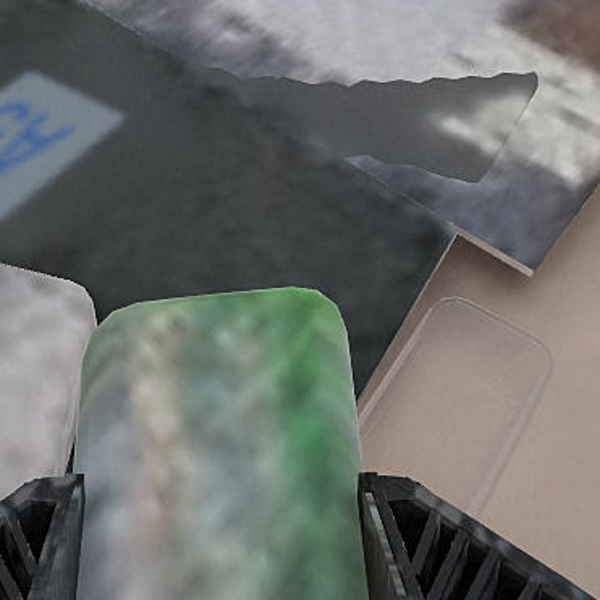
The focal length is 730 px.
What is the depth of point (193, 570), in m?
0.07
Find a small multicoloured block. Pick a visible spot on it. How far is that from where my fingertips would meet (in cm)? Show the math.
Where the fingertips would meet: pixel (221, 577), depth ≈ 7.3 cm
Small multicoloured block: pixel (235, 519), depth ≈ 6.8 cm
Forward = object depth - fingertip depth = 6.8 - 7.3 = -0.5 cm
Right of the fingertips ≈ 0.1 cm
Down from the fingertips ≈ -0.8 cm
Total distance = √(forward² + right² + down²) = √((-0.5)² + 0.1² + (-0.8)²) = 0.9 cm
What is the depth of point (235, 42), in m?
0.21
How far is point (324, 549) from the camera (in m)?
0.07
